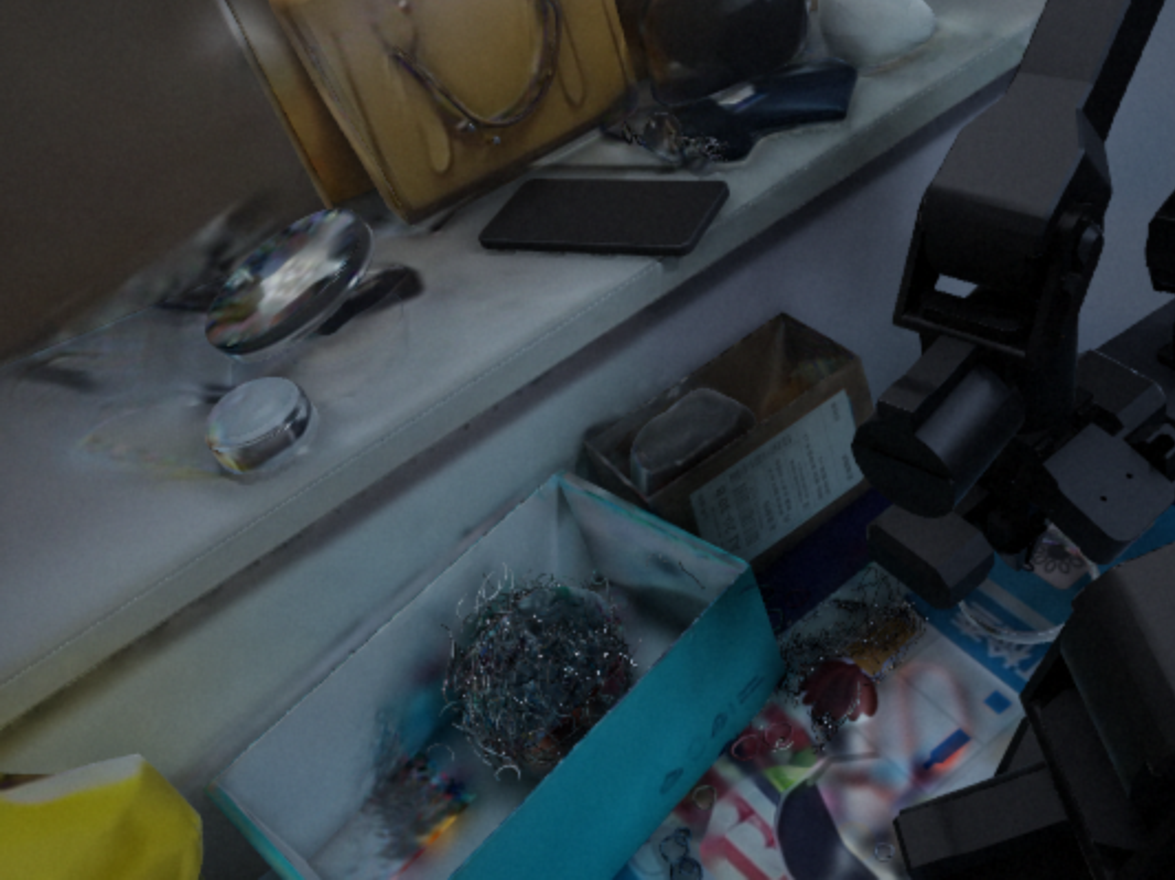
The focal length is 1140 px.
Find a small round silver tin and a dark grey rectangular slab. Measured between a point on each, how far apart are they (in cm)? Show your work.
Small round silver tin: pixel (278, 428), depth ≈ 63.7 cm
Dark grey rectangular slab: pixel (539, 226), depth ≈ 75.3 cm
Offset in the image plane ≈ 18.7 cm
Depth offset = 75.3 - 63.7 = 11.6 cm
Straight-line distance = √(offset in the image plane² + depth offset²) = √(18.7² + 11.6²) = 22.0 cm
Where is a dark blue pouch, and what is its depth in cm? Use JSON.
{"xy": [821, 87], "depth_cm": 79.3}
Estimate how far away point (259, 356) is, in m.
0.67
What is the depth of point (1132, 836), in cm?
33.0
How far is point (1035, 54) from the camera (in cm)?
51.1
